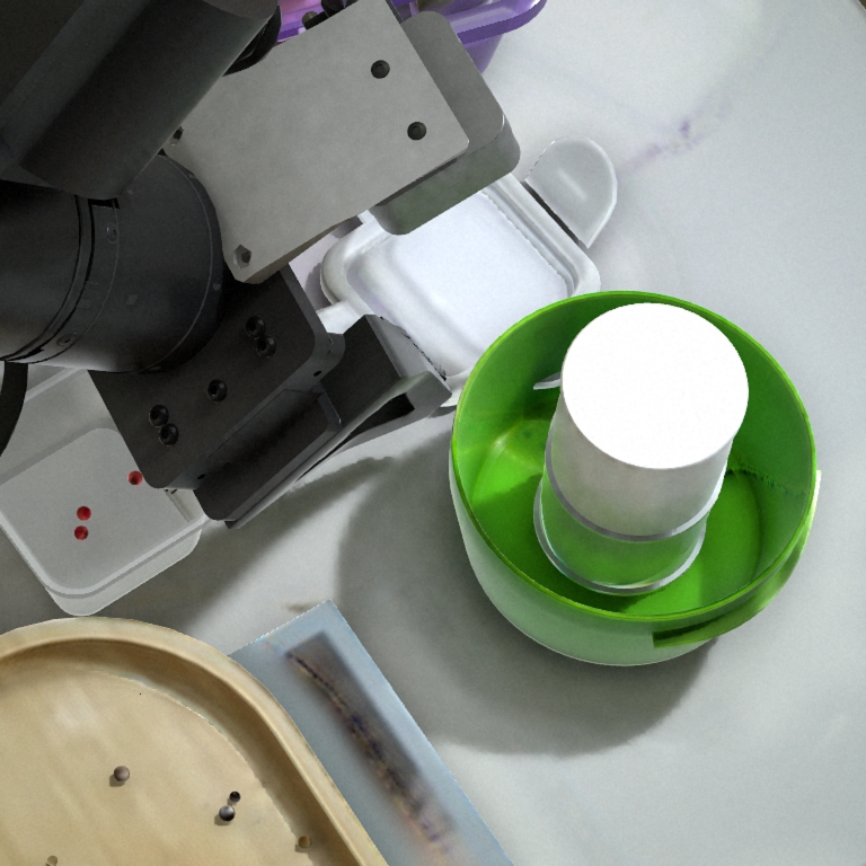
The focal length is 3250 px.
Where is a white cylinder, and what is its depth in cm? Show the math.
Position in the image: (626, 442)
Edge pixels: (615, 541), (674, 306)
Apparent span = sqrt((674 - 615)^2 + (541 - 306)^2) = 242 px
Physical span ≈ 6.6 cm
Distance from the camera = focal length * physical span / apparent span = 3250 * 6.6 / 242 = 88.6 cm
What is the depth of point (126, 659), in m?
0.857
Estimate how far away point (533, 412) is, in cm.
93.3
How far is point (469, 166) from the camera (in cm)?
81.3
